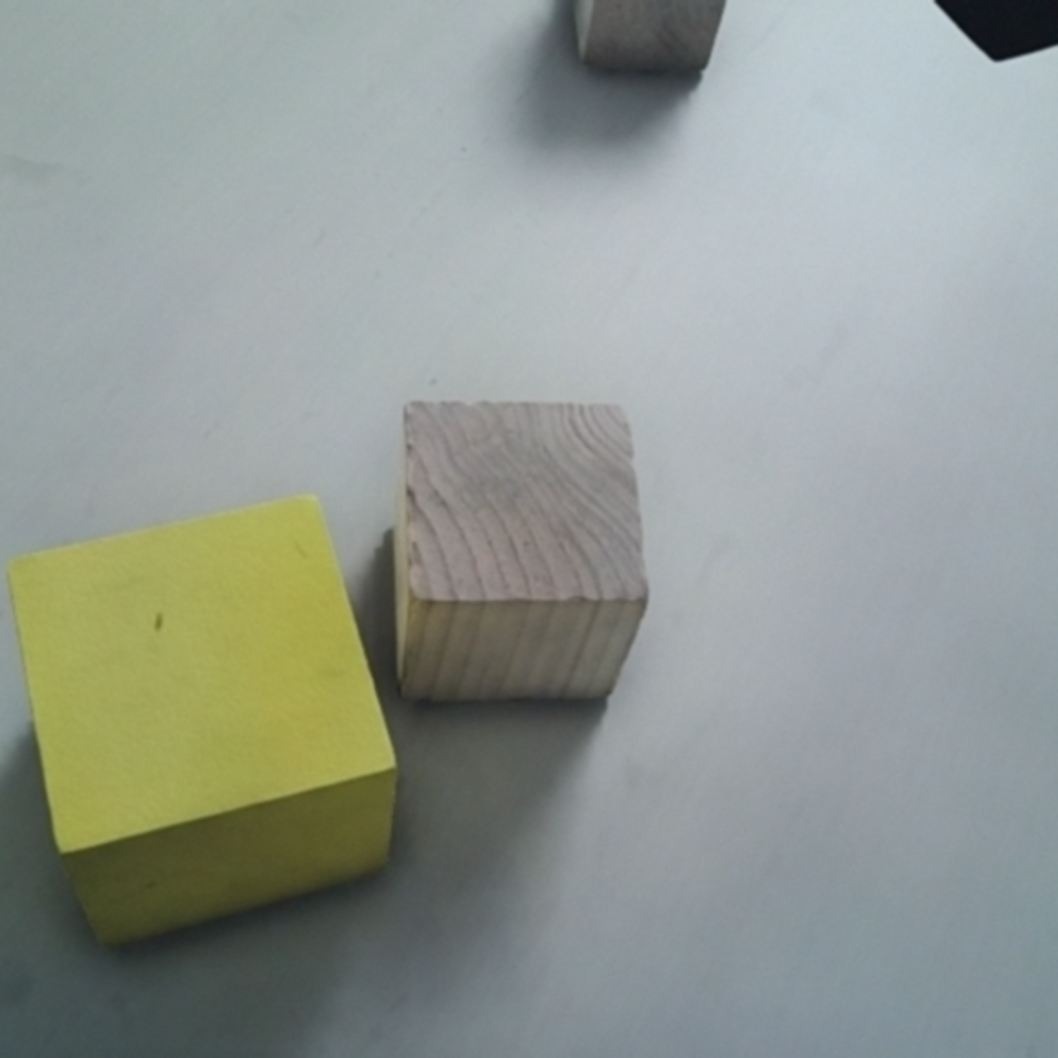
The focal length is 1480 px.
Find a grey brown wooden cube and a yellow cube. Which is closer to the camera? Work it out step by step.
Grey brown wooden cube: pixel (495, 551), depth ≈ 30.3 cm
Yellow cube: pixel (237, 731), depth ≈ 26.5 cm
Depths: 26.5 < 30.3
Closer to the camera: yellow cube
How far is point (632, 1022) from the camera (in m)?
0.308
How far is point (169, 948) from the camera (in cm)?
30.3
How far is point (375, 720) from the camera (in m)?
0.270
